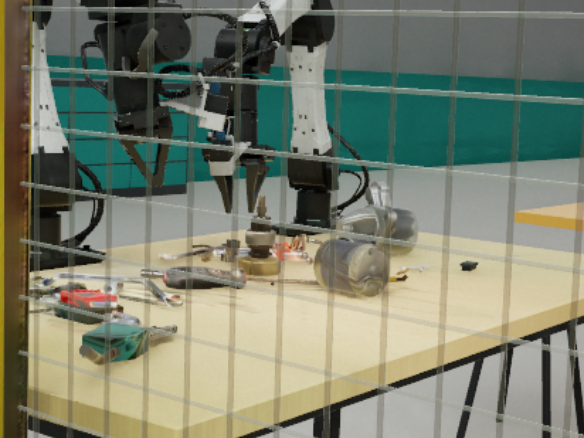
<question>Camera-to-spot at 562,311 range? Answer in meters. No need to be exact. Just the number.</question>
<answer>1.5</answer>
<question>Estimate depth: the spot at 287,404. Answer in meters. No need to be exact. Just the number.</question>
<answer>1.1</answer>
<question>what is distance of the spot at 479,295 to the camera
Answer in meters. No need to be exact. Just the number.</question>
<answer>1.6</answer>
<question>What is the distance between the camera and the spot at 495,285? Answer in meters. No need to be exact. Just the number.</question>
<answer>1.7</answer>
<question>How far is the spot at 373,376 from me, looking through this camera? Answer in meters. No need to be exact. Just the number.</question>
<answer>1.2</answer>
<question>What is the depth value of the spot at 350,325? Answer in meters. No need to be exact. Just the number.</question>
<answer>1.4</answer>
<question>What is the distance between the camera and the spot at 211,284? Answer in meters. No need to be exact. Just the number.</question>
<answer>1.5</answer>
